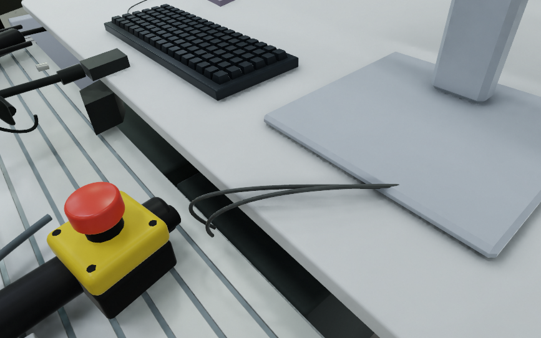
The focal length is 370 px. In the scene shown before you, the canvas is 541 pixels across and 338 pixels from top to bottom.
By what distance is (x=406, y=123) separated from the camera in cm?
36.2

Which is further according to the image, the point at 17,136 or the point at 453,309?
the point at 17,136

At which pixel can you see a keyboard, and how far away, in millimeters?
(173,30), 564 millimeters

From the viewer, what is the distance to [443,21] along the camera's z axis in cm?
61.5

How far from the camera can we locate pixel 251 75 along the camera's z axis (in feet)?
1.479

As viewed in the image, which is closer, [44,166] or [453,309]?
[453,309]

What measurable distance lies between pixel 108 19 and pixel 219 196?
0.434 m

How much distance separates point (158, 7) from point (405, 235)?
1.988 feet

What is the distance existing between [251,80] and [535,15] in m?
0.528

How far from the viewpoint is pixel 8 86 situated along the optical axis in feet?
2.150

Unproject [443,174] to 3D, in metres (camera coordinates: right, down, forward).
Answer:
(0.142, 0.004, 0.303)

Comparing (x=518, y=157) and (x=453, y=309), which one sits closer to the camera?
(x=453, y=309)

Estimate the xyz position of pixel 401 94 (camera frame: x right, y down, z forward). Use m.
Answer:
(0.146, -0.084, 0.406)

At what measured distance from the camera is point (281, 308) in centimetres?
31.2

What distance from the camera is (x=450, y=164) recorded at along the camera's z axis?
12.27 inches

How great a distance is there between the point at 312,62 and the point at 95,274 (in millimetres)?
379

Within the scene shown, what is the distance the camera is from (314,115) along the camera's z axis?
379 millimetres

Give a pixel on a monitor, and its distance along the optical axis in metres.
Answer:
(473,148), 0.327 metres

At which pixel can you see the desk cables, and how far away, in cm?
(198, 218), 33.5 cm

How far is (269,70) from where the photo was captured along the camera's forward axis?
1.520 ft
